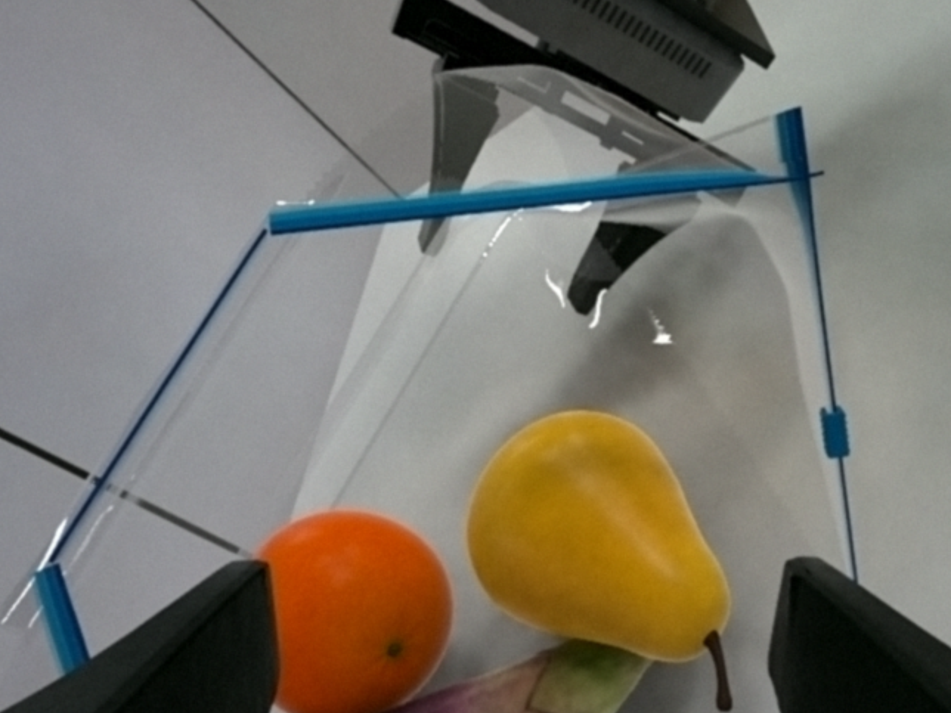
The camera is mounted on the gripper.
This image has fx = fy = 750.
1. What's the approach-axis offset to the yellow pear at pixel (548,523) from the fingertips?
Around 3 in
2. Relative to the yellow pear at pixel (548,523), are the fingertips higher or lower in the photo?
Lower
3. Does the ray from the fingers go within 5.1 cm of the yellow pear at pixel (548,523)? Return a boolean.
True
